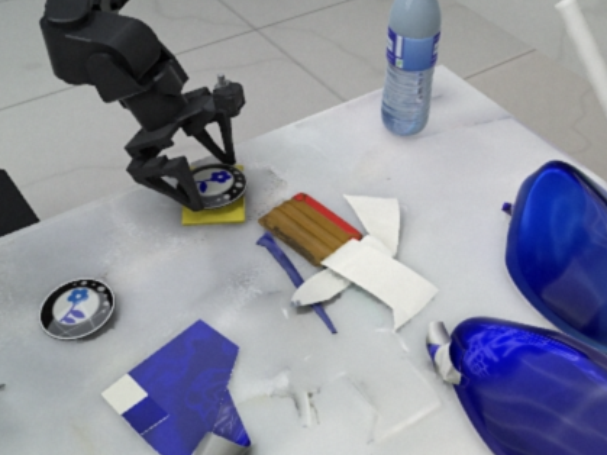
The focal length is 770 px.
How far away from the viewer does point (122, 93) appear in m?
0.82

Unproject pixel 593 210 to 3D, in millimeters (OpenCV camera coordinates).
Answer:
(296, -17, 764)

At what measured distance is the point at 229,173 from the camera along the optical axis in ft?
3.05

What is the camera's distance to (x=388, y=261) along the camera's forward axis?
0.84 meters

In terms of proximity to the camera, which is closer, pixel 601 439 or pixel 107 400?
pixel 601 439

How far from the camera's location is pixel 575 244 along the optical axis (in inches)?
30.38

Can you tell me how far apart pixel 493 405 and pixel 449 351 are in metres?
0.08

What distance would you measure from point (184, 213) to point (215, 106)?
0.466ft

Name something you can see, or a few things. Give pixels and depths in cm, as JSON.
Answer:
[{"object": "blue sheet", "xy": [190, 405], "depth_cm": 72.1}, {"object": "round emblem", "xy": [223, 193], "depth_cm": 90.3}, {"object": "glossy blue rounded shell", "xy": [584, 254], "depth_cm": 76.4}, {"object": "water bottle", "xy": [412, 64], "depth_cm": 92.7}]

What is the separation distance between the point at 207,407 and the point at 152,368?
71 mm

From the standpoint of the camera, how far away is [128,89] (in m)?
0.81

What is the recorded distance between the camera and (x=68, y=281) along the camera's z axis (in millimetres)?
821

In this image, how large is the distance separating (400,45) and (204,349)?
16.74 inches

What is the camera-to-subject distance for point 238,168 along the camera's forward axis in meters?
0.94

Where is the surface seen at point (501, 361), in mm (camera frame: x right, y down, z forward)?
(186, 126, 709)

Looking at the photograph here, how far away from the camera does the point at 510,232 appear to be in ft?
2.78
